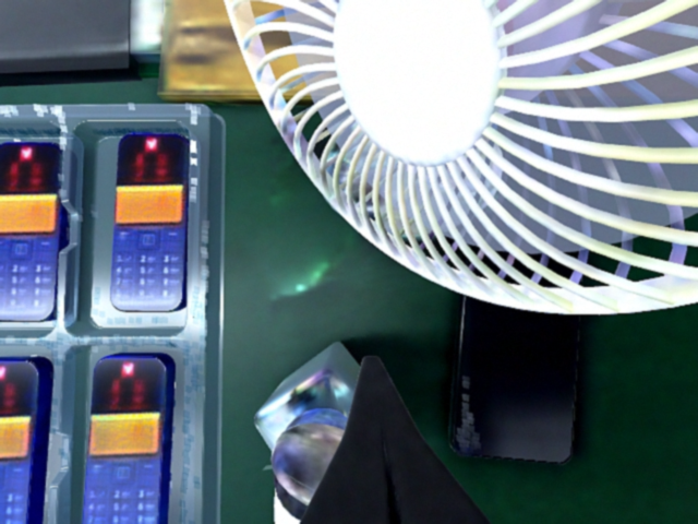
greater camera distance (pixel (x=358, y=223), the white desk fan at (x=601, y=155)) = pixel (x=358, y=223)
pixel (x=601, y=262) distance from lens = 237 mm
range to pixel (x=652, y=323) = 235 mm
